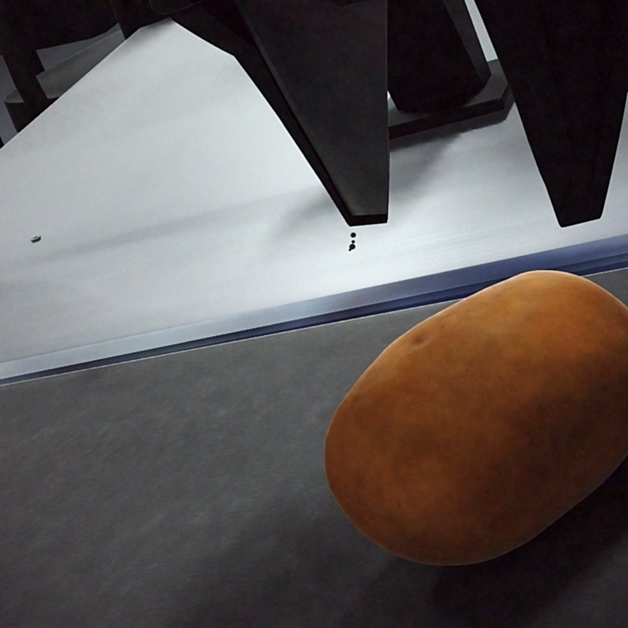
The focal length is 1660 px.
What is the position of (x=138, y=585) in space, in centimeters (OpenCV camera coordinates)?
(-4.8, 7.4, 45.5)

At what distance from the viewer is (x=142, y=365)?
1.996 feet

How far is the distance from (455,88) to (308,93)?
32.8 centimetres

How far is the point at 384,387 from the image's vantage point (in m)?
0.384

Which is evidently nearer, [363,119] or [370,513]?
[370,513]

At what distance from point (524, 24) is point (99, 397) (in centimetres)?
30.5

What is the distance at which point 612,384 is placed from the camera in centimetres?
39.3

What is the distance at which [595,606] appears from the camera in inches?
14.67

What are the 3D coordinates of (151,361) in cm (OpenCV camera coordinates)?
(-6.0, 1.7, 60.9)

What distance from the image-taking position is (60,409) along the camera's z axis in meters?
0.596

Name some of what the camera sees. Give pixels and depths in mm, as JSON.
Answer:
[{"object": "brown potato vegetable", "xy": [428, 442], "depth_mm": 374}]

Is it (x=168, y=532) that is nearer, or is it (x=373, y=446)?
(x=373, y=446)

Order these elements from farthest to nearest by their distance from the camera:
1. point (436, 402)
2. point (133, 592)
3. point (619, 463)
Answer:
point (133, 592) → point (619, 463) → point (436, 402)

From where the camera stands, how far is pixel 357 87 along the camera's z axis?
1.405ft

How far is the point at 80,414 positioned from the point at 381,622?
21.7 cm

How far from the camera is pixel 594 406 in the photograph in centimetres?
38.9

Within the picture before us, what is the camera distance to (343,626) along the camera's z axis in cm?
40.0
